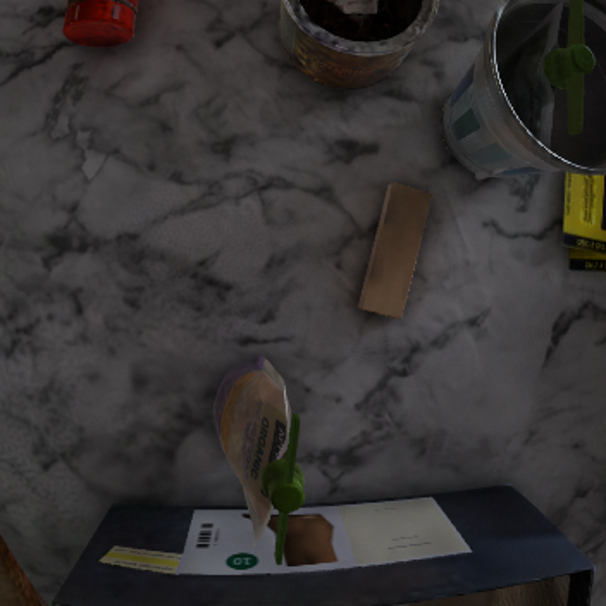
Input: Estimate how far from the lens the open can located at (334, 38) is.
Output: about 24.8cm
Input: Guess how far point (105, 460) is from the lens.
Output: about 31.9cm
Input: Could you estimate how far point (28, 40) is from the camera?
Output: about 29.3cm
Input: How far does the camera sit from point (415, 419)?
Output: about 32.8cm
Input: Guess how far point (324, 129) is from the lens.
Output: about 31.1cm
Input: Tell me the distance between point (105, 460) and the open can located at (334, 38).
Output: about 28.5cm
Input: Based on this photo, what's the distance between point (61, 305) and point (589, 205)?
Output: about 35.0cm
